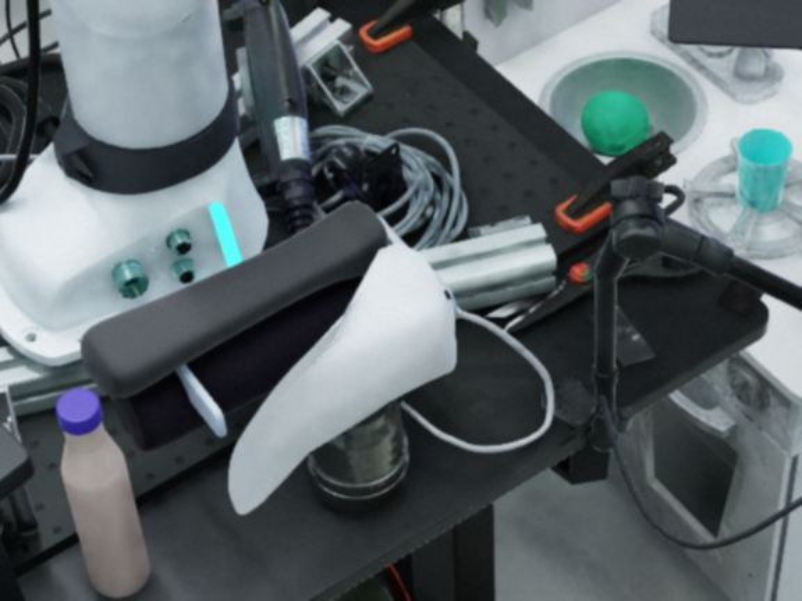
1. The teal cup width (m)? Reply in plain English.
The teal cup: about 0.04m.
2. Depth reading at the glass jar (m)? Reply in plain English.
Depth: 1.43m.
3. Give me the width of the drinking bottle, please. Answer in m. Reply in plain English.
Around 0.04m, I'd say.
4. How much length does the teal cup have (m)? Reply in plain English.
close to 0.08m
